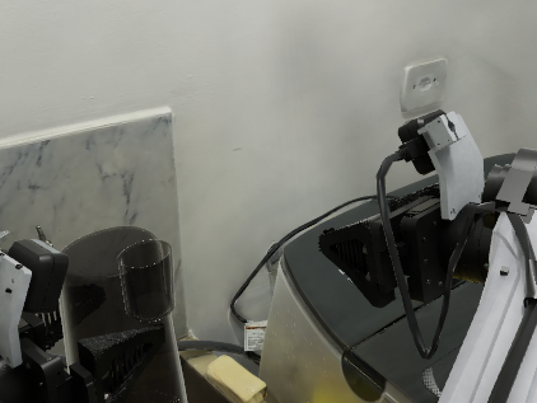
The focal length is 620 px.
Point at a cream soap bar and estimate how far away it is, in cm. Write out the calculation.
Pixel: (252, 385)
Endpoints: (226, 395), (246, 368)
Span in pixels = √((246 - 226)² + (395 - 368)²) = 34 px
Real span ≈ 4.3 cm
Distance from the camera = focal length · real span / span in pixels = 620 · 4.3 / 34 = 78.4 cm
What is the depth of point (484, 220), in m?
0.374
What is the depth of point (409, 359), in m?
0.710
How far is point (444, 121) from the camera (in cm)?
41.9
